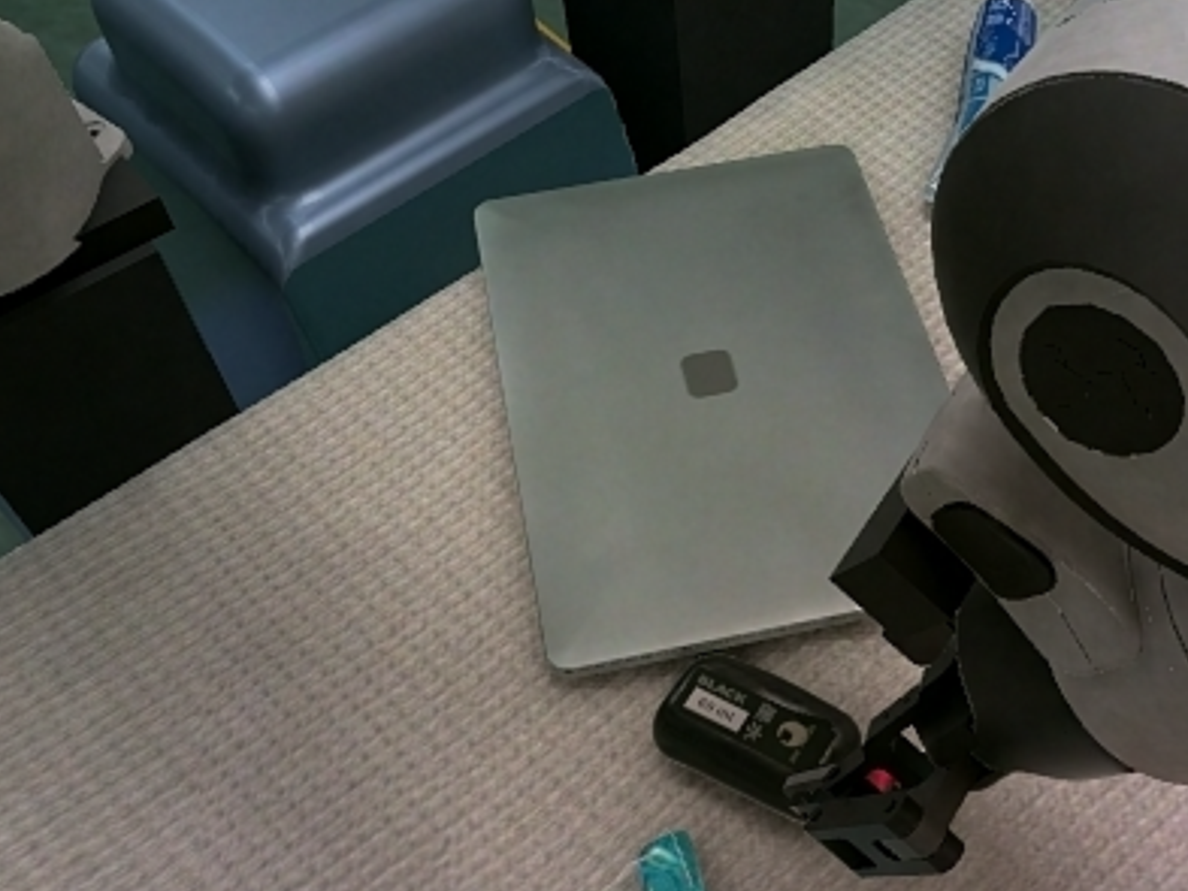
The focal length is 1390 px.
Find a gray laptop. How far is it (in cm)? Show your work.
Pixel: (648, 391)
Endpoints: (511, 442), (942, 372)
Size in the image = √((942 - 511)² + (442 - 372)²) = 437 px
Actual size ≈ 21.2 cm
Distance = focal length × actual size / size in the image = 1390 × 21.2 / 437 = 67.4 cm
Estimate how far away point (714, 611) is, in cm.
60.5
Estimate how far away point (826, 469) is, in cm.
64.8
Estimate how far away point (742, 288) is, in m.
0.715
